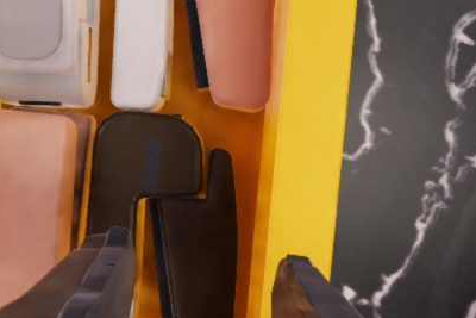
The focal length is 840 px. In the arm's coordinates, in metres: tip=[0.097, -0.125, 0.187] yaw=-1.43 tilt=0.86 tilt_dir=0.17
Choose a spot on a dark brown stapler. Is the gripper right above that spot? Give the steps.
Dark brown stapler: pixel (120, 149)
Going straight down, the gripper lands at: (214, 203)
Error right in the image ≈ -0.026 m
Error up in the image ≈ 0.014 m
Image right, in the arm's axes = (cos(yaw), sin(yaw)) = (cos(-1.43), sin(-1.43)) = (0.140, -0.990)
Image up, in the arm's axes = (-sin(yaw), cos(yaw)) = (0.990, 0.140)
Move = error right · image right + error up · image up = -0.026 · (0.140, -0.990) + 0.014 · (0.990, 0.140) = (0.010, 0.028) m
Target = tip + move = (0.097, -0.125) + (0.010, 0.028) = (0.107, -0.097) m
Length of the move = √(0.010² + 0.028²) = 0.030 m
Lined up (within 0.02 m)? 0.030 ≥ 0.02, so no
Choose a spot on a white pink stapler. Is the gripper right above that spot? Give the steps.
White pink stapler: pixel (237, 48)
Going straight down, the gripper lands at: (214, 203)
Error right in the image ≈ 0.005 m
Error up in the image ≈ 0.043 m
Image right, in the arm's axes = (cos(yaw), sin(yaw)) = (cos(-1.43), sin(-1.43)) = (0.140, -0.990)
Image up, in the arm's axes = (-sin(yaw), cos(yaw)) = (0.990, 0.140)
Move = error right · image right + error up · image up = 0.005 · (0.140, -0.990) + 0.043 · (0.990, 0.140) = (0.043, 0.001) m
Target = tip + move = (0.097, -0.125) + (0.043, 0.001) = (0.140, -0.124) m
Length of the move = √(0.043² + 0.001²) = 0.043 m
Lined up (within 0.02 m)? 0.043 ≥ 0.02, so no
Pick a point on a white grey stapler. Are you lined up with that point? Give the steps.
White grey stapler: pixel (44, 51)
Going straight down, the gripper lands at: (214, 203)
Error right in the image ≈ -0.044 m
Error up in the image ≈ 0.039 m
Image right, in the arm's axes = (cos(yaw), sin(yaw)) = (cos(-1.43), sin(-1.43)) = (0.140, -0.990)
Image up, in the arm's axes = (-sin(yaw), cos(yaw)) = (0.990, 0.140)
Move = error right · image right + error up · image up = -0.044 · (0.140, -0.990) + 0.039 · (0.990, 0.140) = (0.032, 0.049) m
Target = tip + move = (0.097, -0.125) + (0.032, 0.049) = (0.129, -0.076) m
Length of the move = √(0.032² + 0.049²) = 0.059 m
Lined up (within 0.02 m)? 0.059 ≥ 0.02, so no
